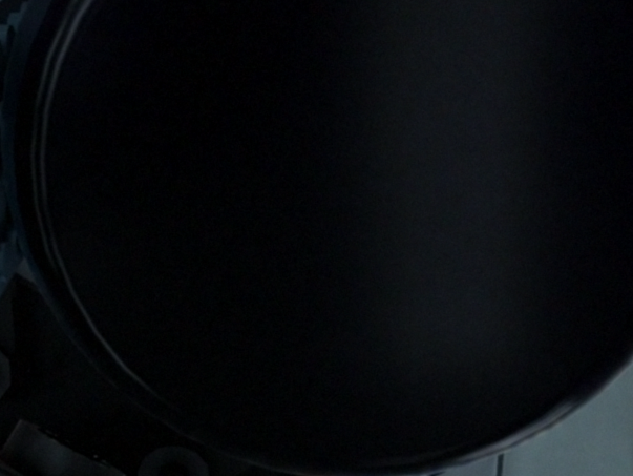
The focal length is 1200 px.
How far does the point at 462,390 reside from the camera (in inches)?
3.90

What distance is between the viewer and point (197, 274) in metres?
0.096

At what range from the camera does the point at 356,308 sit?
96 mm

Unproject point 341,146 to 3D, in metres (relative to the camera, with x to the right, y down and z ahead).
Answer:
(0.002, -0.007, 0.091)

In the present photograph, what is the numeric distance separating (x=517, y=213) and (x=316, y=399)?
0.023m

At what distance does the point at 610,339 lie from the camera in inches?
3.81

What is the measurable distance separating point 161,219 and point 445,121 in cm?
2.3

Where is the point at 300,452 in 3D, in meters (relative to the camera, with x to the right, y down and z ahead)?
(-0.001, 0.018, 0.102)

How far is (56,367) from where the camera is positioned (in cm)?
18.9

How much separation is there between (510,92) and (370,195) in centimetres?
1.3

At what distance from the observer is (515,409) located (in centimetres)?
10.0

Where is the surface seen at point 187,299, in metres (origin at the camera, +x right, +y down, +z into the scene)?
(-0.010, 0.005, 0.097)

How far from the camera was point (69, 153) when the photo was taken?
0.092 meters

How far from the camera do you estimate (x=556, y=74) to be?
0.088m

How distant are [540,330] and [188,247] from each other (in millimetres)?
29

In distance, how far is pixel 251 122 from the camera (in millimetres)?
91

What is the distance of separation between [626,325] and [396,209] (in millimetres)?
21
